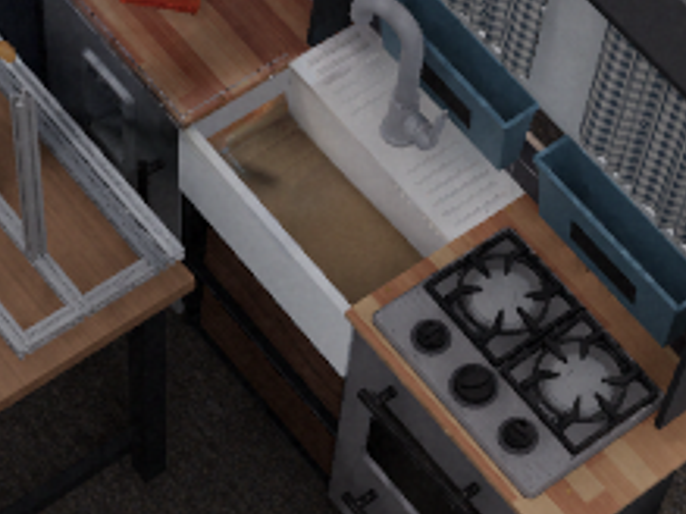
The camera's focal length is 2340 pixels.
<question>what depth is the oven door near (389,459) at
Measure in feet. Tell me briefly.</question>
<answer>Somewhere near 9.8 feet.</answer>
<question>If you stretched a string from point (455,36) straight to the oven door near (389,459), how long would it be? Measure in feet. Tell me briefly.</question>
<answer>Roughly 1.8 feet.</answer>
<question>How far from the camera would you say point (646,199) is? Measure in feet. Tell me briefly.</question>
<answer>Roughly 8.6 feet.</answer>
<question>Give the depth of the tap spout near (408,67) relative to the camera. Measure in feet. Tell me briefly.</question>
<answer>9.1 feet, roughly.</answer>
<question>In this image, is point (581,180) over 4 feet away from the camera?</question>
<answer>yes</answer>
<question>From this vantage point, how far off is point (230,45)? Measure in feet. Tell me briefly.</question>
<answer>About 9.8 feet.</answer>
